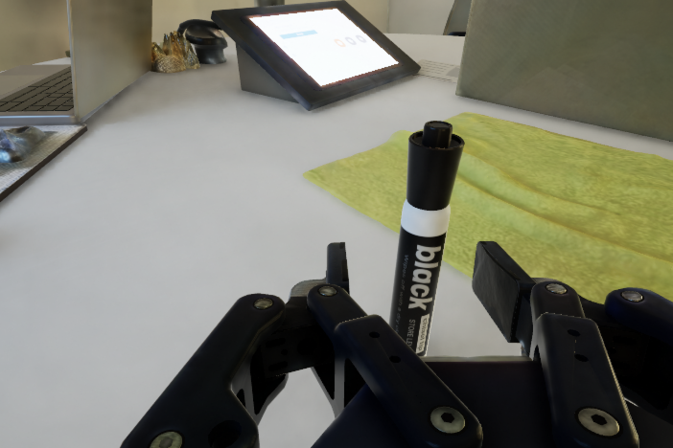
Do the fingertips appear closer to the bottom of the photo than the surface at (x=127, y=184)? Yes.
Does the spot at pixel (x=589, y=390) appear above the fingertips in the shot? No.
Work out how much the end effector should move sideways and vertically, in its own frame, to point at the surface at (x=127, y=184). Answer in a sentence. Aligning the claw with the surface at (x=127, y=184) in gripper coordinates takes 20.5cm to the left and 2.1cm down.
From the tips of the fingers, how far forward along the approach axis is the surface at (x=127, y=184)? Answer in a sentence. Along the tool axis, the surface at (x=127, y=184) sits beyond the tool tip by 20.7cm.
